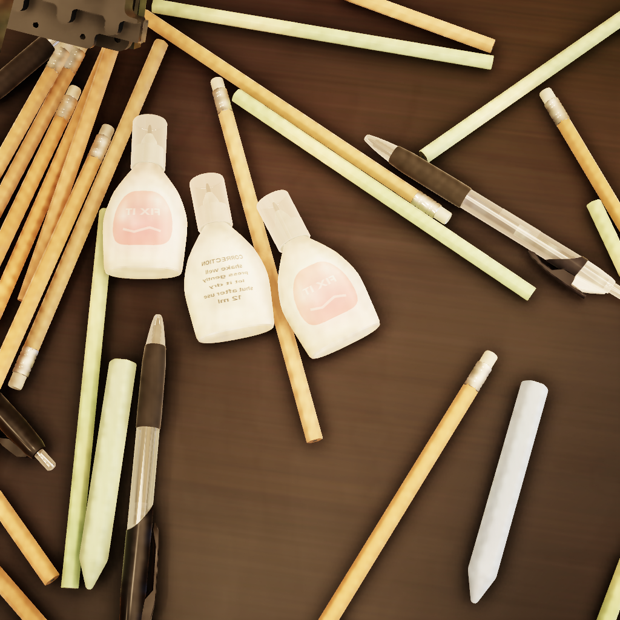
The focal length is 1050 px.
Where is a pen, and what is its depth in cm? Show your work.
Location: (425, 170)
Edges: (388, 141), (605, 293)
Span in the image = sqrt((605 - 388)^2 + (293 - 141)^2) = 265 px
Real span: about 12.4 cm
Depth = focal length * real span / span in the image = 1050 * 12.4 / 265 = 49.1 cm
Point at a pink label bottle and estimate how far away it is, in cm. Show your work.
Location: (322, 292)
Edges: (293, 238), (347, 345)
Span in the image = sqrt((347 - 293)^2 + (345 - 238)^2) = 120 px
Real span: about 5.5 cm
Depth = focal length * real span / span in the image = 1050 * 5.5 / 120 = 48.1 cm
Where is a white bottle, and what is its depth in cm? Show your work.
Location: (238, 298)
Edges: (213, 221), (237, 338)
Span in the image = sqrt((237 - 213)^2 + (338 - 221)^2) = 119 px
Real span: about 5.5 cm
Depth = focal length * real span / span in the image = 1050 * 5.5 / 119 = 48.5 cm
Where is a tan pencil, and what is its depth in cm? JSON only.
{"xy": [54, 208], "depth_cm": 49.2}
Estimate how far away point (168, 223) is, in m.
0.480
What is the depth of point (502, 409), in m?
0.473
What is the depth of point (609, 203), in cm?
49.8
